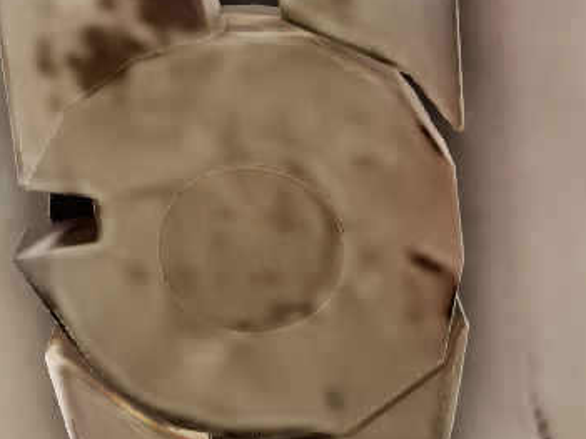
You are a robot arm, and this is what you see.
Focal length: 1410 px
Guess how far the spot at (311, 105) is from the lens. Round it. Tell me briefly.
Relative to the camera, the spot at (311, 105) sits at a depth of 8cm.
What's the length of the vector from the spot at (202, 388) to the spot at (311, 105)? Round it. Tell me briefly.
The segment joining the spot at (202, 388) and the spot at (311, 105) has a length of 2cm.
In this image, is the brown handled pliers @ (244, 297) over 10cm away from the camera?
No
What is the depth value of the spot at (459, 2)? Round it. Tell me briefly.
The depth of the spot at (459, 2) is 9cm.
